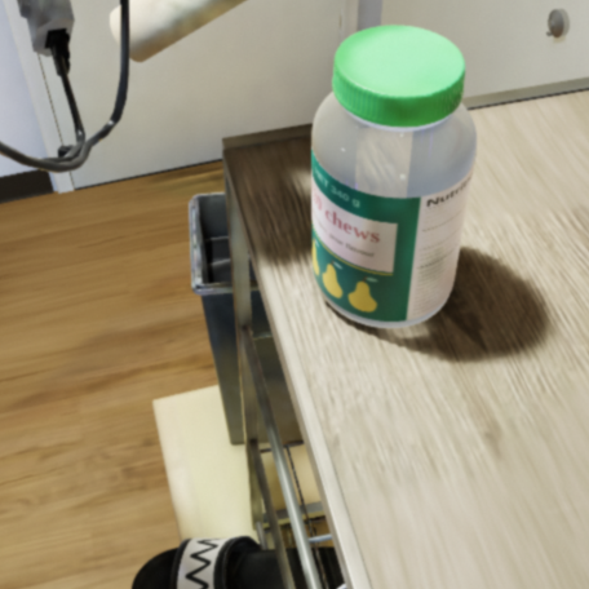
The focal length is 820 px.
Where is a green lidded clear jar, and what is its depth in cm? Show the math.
Location: (371, 171)
Edge pixels: (311, 206), (464, 218)
Apparent span = √((464 - 311)² + (218 - 206)²) = 153 px
True span ≈ 8.0 cm
Depth = focal length × true span / apparent span = 820 × 8.0 / 153 = 42.9 cm
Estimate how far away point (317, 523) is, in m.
1.041
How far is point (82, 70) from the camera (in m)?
2.343
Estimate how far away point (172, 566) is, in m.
1.010
